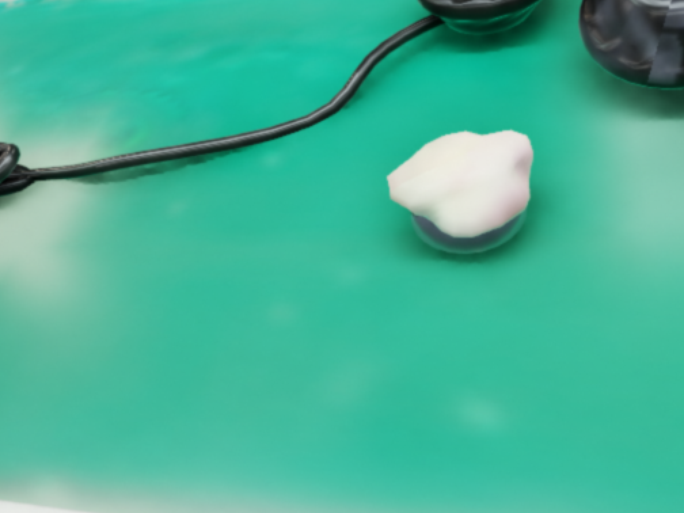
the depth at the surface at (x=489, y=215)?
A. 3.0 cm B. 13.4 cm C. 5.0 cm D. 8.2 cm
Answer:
B. 13.4 cm
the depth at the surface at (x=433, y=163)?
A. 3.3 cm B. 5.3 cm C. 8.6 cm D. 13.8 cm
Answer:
D. 13.8 cm
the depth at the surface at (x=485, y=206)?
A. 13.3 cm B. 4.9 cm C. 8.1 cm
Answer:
A. 13.3 cm
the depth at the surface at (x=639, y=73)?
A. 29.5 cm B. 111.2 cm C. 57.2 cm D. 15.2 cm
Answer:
D. 15.2 cm
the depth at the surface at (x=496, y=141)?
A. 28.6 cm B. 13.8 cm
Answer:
B. 13.8 cm
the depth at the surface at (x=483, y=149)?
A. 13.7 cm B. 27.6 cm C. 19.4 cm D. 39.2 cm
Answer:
A. 13.7 cm
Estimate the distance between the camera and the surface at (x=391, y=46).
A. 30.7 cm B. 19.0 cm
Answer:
B. 19.0 cm
